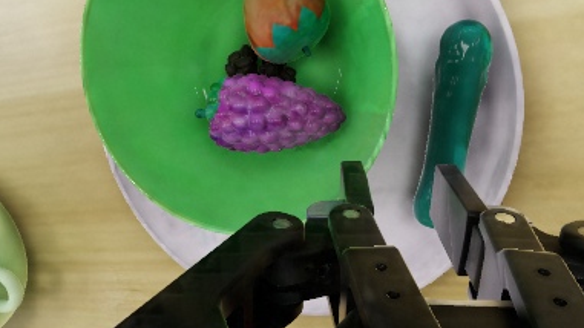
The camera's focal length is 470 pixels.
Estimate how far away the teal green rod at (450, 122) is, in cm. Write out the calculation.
Actual span: about 2.1 cm
Endpoints: (431, 119), (473, 127)
Span in the image = sqrt((473 - 431)^2 + (127 - 119)^2) = 43 px
Distance = focal length * actual span / span in the image = 470 * 2.1 / 43 = 23.0 cm
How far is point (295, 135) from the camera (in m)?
0.252
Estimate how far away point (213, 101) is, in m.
0.252
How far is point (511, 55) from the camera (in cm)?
22.4
